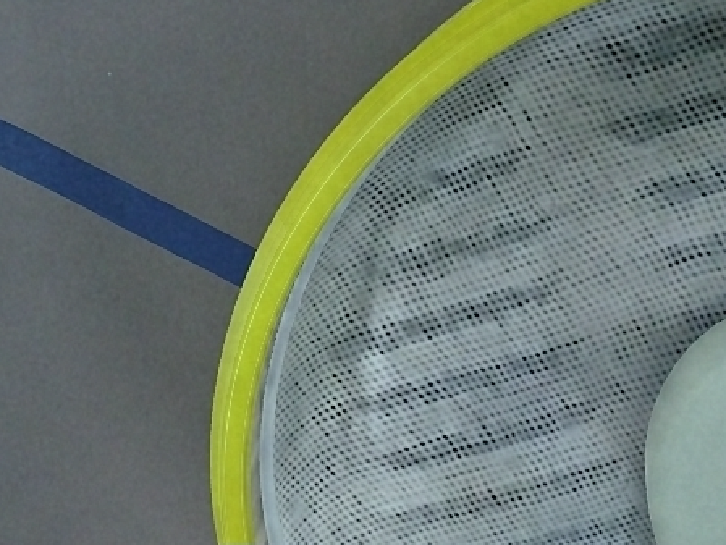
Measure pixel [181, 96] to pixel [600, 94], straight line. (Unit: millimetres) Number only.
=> 94
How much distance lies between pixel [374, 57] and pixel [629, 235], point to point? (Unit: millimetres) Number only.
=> 68
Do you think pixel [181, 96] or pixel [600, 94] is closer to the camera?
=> pixel [600, 94]
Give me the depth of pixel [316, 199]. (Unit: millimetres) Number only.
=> 242
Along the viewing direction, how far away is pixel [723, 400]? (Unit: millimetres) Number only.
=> 247
